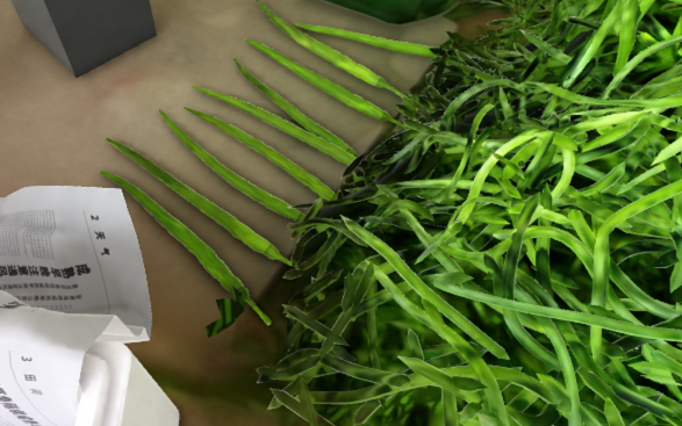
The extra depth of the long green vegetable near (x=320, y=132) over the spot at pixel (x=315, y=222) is 6.4 in.
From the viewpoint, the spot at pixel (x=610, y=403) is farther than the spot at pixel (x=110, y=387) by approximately 3.8 in.
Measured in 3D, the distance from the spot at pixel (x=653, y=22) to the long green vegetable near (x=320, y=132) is 15.9 in.
